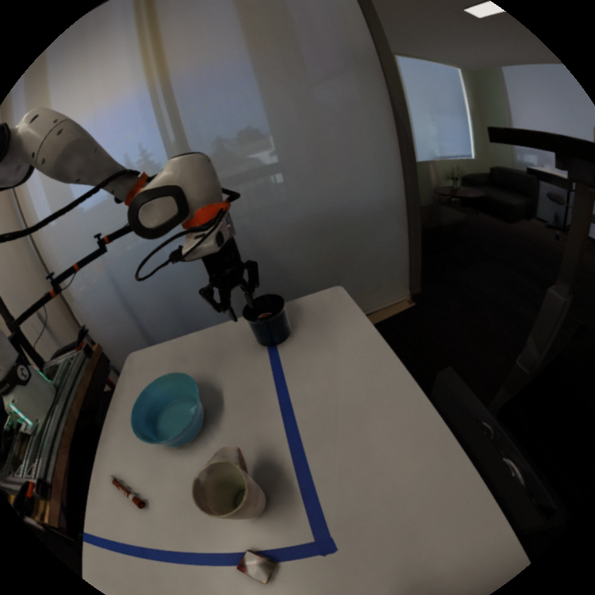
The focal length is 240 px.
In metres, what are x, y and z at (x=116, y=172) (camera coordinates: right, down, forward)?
(-0.360, -0.249, 0.347)

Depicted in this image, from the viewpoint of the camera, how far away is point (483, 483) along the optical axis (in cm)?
20.9

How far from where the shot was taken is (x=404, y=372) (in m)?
0.433

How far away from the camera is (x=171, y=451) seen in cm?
37.7

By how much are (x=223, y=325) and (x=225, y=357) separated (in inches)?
5.74

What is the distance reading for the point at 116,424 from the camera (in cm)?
44.2

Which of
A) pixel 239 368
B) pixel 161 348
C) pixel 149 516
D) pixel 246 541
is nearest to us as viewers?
pixel 246 541

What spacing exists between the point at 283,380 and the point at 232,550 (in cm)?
35.0

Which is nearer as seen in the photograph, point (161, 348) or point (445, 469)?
point (445, 469)

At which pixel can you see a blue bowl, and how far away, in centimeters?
(181, 414), 45.2 centimeters

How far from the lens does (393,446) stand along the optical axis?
1.043 ft

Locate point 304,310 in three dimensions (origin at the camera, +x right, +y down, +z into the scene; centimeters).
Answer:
(2.1, 3.6, 67.9)

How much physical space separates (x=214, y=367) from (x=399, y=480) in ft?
1.554

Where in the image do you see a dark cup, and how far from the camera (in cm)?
(266,330), 55.0 cm

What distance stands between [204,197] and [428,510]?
596 mm

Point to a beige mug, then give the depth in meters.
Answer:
[218, 489], 0.272 meters

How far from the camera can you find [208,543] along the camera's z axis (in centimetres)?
22.1

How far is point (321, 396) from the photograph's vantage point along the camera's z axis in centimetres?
43.7

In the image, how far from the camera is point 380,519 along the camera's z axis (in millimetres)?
226

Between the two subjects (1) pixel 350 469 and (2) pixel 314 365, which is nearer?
(1) pixel 350 469
